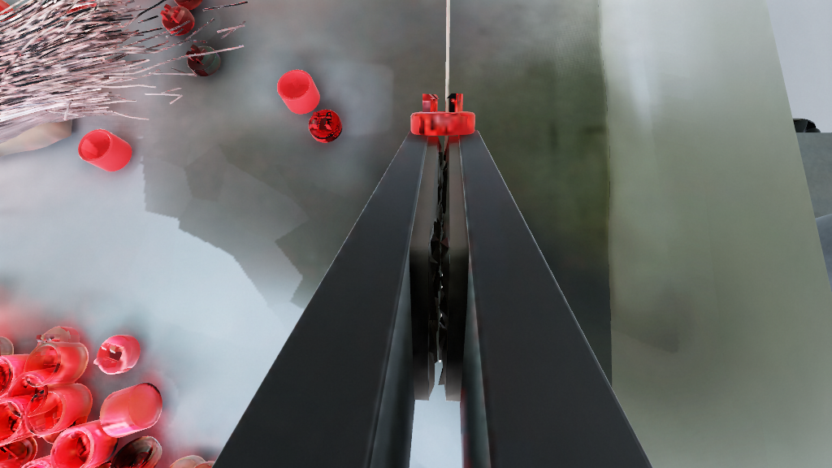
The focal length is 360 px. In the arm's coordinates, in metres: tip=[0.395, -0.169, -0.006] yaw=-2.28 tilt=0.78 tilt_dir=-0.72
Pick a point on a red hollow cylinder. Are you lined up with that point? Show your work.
Red hollow cylinder: pixel (96, 142)
Going straight down, the gripper lands at: (441, 244)
Offset right in the image ≈ -0.142 m
Offset up in the image ≈ 0.039 m
Image right, in the arm's axes = (cos(yaw), sin(yaw)) = (cos(-2.28), sin(-2.28)) = (-0.651, -0.759)
Image up, in the arm's axes = (-sin(yaw), cos(yaw)) = (0.759, -0.651)
Move = offset right × image right + offset up × image up = -0.142 × (-0.651, -0.759) + 0.039 × (0.759, -0.651) = (0.122, 0.082) m
Goal = tip + move = (0.395, -0.169) + (0.122, 0.082) = (0.517, -0.087) m
Length of the move = √(0.122² + 0.082²) = 0.147 m
Lined up (within 0.02 m)? 0.147 ≥ 0.02, so no
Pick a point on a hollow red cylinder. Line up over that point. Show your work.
Hollow red cylinder: pixel (306, 93)
Going straight down, the gripper lands at: (441, 244)
Offset right in the image ≈ -0.054 m
Offset up in the image ≈ 0.057 m
Image right, in the arm's axes = (cos(yaw), sin(yaw)) = (cos(-2.28), sin(-2.28)) = (-0.651, -0.759)
Image up, in the arm's axes = (-sin(yaw), cos(yaw)) = (0.759, -0.651)
Move = offset right × image right + offset up × image up = -0.054 × (-0.651, -0.759) + 0.057 × (0.759, -0.651) = (0.078, 0.004) m
Goal = tip + move = (0.395, -0.169) + (0.078, 0.004) = (0.473, -0.165) m
Length of the move = √(0.078² + 0.004²) = 0.078 m
Lined up before moving (within 0.02 m)? 0.078 ≥ 0.02, so no
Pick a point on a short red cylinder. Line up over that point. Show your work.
Short red cylinder: pixel (120, 342)
Going straight down, the gripper lands at: (441, 244)
Offset right in the image ≈ -0.113 m
Offset up in the image ≈ -0.039 m
Image right, in the arm's axes = (cos(yaw), sin(yaw)) = (cos(-2.28), sin(-2.28)) = (-0.651, -0.759)
Image up, in the arm's axes = (-sin(yaw), cos(yaw)) = (0.759, -0.651)
Move = offset right × image right + offset up × image up = -0.113 × (-0.651, -0.759) + (-0.039) × (0.759, -0.651) = (0.044, 0.111) m
Goal = tip + move = (0.395, -0.169) + (0.044, 0.111) = (0.439, -0.058) m
Length of the move = √(0.044² + 0.111²) = 0.119 m
Lined up before moving (within 0.02 m)? 0.119 ≥ 0.02, so no
